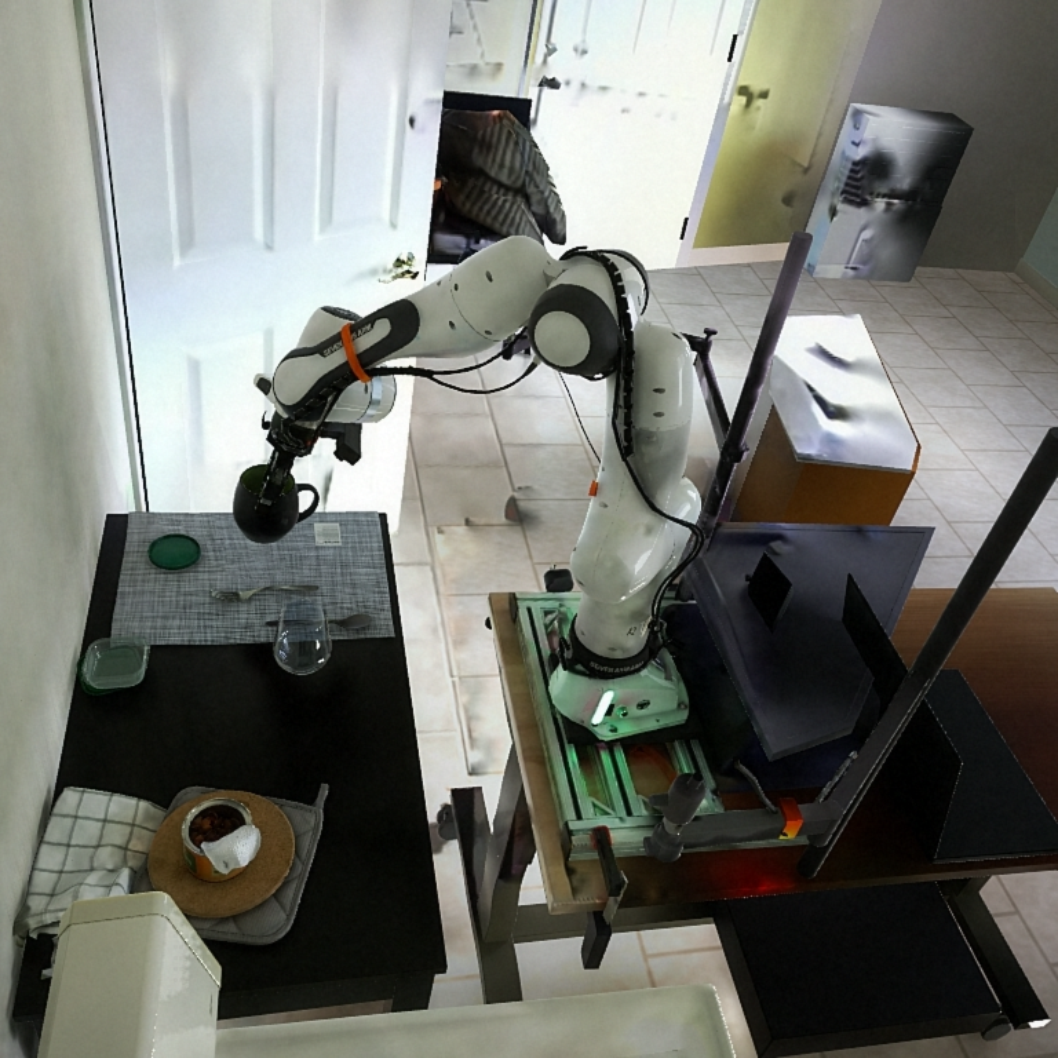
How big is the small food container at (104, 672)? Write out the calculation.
Actual span ≈ 9.4 cm
Opposite edges: (84, 662), (147, 662)
Apparent span = 147 - 84 = 63 px
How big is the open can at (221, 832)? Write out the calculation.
Actual span ≈ 10.3 cm
Opposite edges: (221, 797), (221, 881)
Apparent span = 881 - 797 = 84 px
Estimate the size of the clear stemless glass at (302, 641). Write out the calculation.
Actual span ≈ 11.6 cm
Opposite edges: (302, 599), (302, 674)
Apparent span = 674 - 599 = 75 px
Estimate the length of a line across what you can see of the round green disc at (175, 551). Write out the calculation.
Actual span ≈ 8.8 cm
Opposite edges: (147, 551), (200, 551)
Apparent span = 200 - 147 = 53 px
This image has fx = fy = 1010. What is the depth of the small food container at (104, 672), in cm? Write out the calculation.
Distance from the camera = focal length × actual span / apparent span = 1010 × 9.4 / 63 = 150.7 cm
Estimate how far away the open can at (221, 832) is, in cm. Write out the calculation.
Distance from the camera = focal length × actual span / apparent span = 1010 × 10.3 / 84 = 123.8 cm
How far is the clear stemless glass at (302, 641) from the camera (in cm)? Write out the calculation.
Distance from the camera = focal length × actual span / apparent span = 1010 × 11.6 / 75 = 156.2 cm
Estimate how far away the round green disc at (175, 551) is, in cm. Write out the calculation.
Distance from the camera = focal length × actual span / apparent span = 1010 × 8.8 / 53 = 167.7 cm
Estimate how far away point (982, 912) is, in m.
2.18
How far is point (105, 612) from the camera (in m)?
1.63
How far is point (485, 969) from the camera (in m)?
1.92
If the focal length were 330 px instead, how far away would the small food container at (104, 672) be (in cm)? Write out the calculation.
Distance from the camera = focal length × actual span / apparent span = 330 × 9.4 / 63 = 49.2 cm
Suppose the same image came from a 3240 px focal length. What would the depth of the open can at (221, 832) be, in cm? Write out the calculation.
Distance from the camera = focal length × actual span / apparent span = 3240 × 10.3 / 84 = 397.3 cm
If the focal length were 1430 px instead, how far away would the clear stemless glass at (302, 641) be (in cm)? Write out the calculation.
Distance from the camera = focal length × actual span / apparent span = 1430 × 11.6 / 75 = 221.2 cm
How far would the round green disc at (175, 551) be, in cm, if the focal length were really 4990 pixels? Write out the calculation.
Distance from the camera = focal length × actual span / apparent span = 4990 × 8.8 / 53 = 828.5 cm
